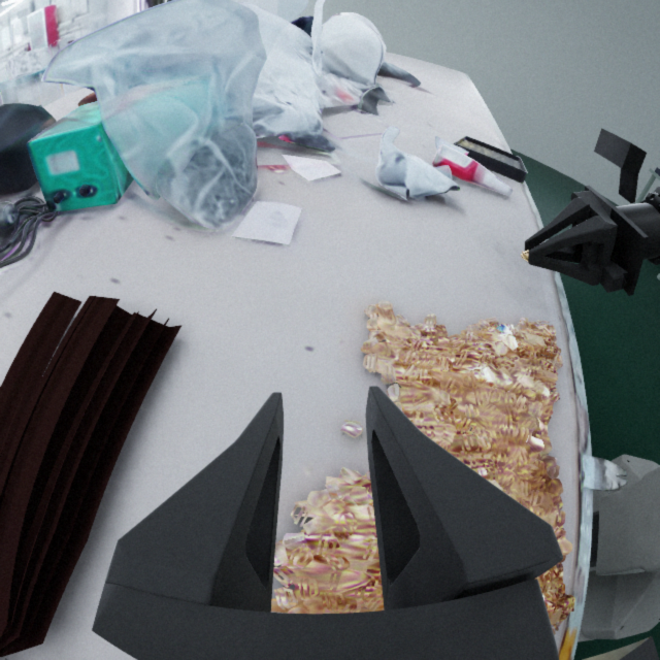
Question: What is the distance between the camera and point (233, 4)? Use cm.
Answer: 19.3 cm

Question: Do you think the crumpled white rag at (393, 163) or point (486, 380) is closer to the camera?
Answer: point (486, 380)

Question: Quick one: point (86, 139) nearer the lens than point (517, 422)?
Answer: no

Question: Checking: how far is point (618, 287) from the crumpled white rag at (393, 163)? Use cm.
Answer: 27.2 cm

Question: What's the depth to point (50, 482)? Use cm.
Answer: 12.9 cm

